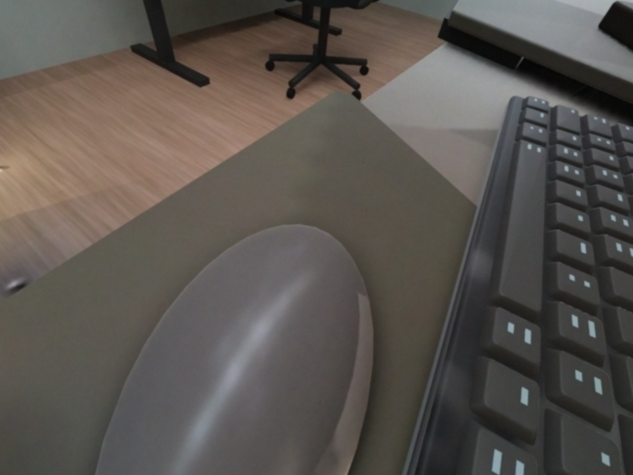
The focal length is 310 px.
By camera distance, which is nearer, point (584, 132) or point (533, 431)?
point (533, 431)

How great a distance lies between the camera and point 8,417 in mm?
76

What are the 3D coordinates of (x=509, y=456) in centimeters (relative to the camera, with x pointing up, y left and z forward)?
(-5.2, -4.5, 7.3)

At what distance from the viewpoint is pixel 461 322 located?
99mm

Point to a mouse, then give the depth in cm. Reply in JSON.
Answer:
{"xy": [222, 434], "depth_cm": 5.3}

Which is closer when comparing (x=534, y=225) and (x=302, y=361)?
(x=302, y=361)

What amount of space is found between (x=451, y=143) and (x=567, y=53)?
13.8 centimetres

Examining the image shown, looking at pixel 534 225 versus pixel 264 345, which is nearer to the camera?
pixel 264 345

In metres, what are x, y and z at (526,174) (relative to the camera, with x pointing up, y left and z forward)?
(0.030, -0.101, 0.152)

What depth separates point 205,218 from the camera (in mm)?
126

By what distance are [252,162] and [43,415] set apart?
11.9cm

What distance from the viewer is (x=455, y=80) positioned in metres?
0.254

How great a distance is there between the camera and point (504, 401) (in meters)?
0.081

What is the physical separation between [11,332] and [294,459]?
0.092 m

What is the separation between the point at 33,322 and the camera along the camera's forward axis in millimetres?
91

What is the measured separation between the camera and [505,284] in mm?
107

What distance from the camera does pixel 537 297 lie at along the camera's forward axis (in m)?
0.105

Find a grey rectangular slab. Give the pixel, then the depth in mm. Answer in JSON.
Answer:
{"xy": [491, 32], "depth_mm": 268}

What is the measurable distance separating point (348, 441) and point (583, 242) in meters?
0.122
